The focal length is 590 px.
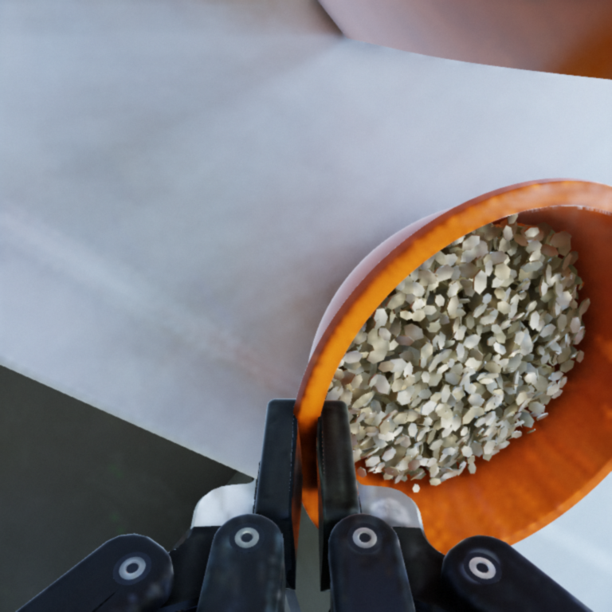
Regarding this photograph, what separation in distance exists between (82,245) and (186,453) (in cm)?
124.8

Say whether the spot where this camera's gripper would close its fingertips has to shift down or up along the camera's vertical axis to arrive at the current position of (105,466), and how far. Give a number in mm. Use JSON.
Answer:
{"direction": "down", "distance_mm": 322}

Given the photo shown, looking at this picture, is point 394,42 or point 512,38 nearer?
point 512,38

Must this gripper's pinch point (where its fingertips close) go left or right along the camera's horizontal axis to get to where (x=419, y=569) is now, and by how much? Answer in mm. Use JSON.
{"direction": "right", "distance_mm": 20}

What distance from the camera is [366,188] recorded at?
17.0 centimetres

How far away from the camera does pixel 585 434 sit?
0.615 ft

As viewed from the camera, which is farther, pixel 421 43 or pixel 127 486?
pixel 127 486

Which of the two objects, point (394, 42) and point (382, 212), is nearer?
point (394, 42)

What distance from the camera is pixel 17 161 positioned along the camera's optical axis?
141 mm

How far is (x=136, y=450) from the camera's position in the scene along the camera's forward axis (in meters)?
1.290

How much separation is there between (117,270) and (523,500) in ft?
0.471

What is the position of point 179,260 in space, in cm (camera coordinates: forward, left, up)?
(16.4, 3.5, 1.3)

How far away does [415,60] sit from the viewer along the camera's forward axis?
6.21 inches

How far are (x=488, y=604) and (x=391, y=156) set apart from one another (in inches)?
4.67

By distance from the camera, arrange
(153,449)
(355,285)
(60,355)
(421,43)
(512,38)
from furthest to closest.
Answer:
(153,449) → (60,355) → (355,285) → (421,43) → (512,38)

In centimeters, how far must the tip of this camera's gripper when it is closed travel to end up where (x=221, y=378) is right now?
4.5

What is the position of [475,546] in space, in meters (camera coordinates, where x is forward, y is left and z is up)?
(0.098, -0.028, -0.040)

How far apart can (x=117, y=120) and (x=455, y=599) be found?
12.6 centimetres

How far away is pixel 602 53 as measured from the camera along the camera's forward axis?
0.065m

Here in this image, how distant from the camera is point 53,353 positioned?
0.531ft

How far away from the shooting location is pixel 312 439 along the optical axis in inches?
5.33

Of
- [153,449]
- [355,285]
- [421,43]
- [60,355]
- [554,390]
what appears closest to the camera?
[421,43]

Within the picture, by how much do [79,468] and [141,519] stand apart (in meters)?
0.214

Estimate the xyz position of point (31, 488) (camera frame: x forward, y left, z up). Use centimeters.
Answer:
(125.6, 58.9, -39.1)

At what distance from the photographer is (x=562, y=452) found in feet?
0.623

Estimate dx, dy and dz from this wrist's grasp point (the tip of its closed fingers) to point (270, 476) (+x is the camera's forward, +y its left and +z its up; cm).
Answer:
(-2.9, 0.7, -0.3)

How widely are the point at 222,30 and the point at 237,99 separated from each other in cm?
1.6
